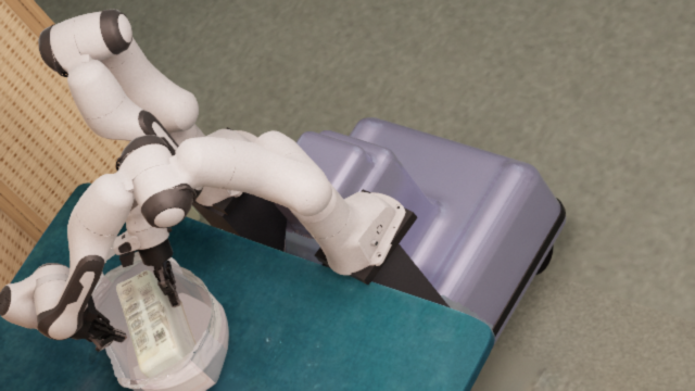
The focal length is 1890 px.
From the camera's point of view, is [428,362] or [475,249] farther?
[475,249]

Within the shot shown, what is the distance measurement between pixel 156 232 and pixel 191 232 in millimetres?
408

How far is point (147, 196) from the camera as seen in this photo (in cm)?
401.6

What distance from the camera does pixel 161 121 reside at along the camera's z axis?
448.2 cm

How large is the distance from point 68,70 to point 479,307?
1.25 metres

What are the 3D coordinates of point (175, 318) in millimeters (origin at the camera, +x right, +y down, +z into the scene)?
(-410, 294, 4505)

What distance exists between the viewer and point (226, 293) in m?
4.61

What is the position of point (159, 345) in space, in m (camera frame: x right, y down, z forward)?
(-0.437, 0.349, 4.391)

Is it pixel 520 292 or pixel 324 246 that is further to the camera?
pixel 520 292

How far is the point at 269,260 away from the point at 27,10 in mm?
1379

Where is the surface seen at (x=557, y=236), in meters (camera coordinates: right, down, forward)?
(0.558, 0.108, 5.026)

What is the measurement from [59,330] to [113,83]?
567mm

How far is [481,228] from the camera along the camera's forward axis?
480.9cm

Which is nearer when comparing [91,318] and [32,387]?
[91,318]

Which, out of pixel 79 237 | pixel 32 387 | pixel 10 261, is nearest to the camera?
pixel 79 237

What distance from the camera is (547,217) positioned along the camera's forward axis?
496.2 cm

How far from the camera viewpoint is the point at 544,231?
4968 mm

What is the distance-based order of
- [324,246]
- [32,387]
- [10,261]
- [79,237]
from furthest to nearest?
[10,261] → [32,387] → [324,246] → [79,237]

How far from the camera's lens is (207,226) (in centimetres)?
475.7

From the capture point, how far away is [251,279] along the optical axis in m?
4.60

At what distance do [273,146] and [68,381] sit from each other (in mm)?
893

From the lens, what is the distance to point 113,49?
13.921 feet

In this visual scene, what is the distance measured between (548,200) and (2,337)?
1.46m
